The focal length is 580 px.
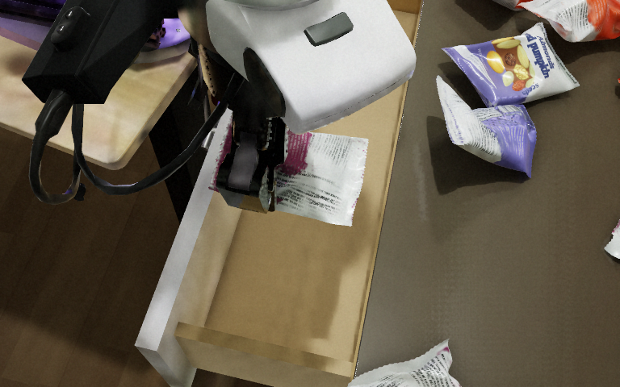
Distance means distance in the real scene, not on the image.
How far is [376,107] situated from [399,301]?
372 mm

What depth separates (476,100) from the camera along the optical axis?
1.786ft

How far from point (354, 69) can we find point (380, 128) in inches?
20.02

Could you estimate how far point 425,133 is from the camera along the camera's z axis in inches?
20.66

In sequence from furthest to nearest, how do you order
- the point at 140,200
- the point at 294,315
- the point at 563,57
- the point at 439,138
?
the point at 140,200 > the point at 294,315 > the point at 563,57 > the point at 439,138

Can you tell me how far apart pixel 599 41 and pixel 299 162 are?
358 millimetres

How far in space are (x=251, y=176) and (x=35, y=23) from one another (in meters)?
0.473

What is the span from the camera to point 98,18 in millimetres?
283

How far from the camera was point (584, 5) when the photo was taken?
1.778ft

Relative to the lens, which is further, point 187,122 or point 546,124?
point 187,122

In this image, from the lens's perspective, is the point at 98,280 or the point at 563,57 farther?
the point at 98,280

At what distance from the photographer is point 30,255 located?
1424 mm

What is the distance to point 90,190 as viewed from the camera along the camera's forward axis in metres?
1.514

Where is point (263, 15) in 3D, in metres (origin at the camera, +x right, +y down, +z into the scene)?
(-0.020, -0.075, 0.246)

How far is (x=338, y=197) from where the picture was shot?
45.2cm

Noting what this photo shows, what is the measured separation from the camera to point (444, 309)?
44.7 centimetres

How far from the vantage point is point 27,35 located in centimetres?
66.4

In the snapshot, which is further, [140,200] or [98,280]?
[140,200]

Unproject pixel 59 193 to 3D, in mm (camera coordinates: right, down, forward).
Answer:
(-648, -1, 1508)

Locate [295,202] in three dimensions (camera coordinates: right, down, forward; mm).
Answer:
(-11, 7, 445)

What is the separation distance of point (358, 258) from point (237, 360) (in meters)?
0.194

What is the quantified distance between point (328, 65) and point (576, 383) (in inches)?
12.65

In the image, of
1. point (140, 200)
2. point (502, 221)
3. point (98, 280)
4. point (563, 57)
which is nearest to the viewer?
point (502, 221)
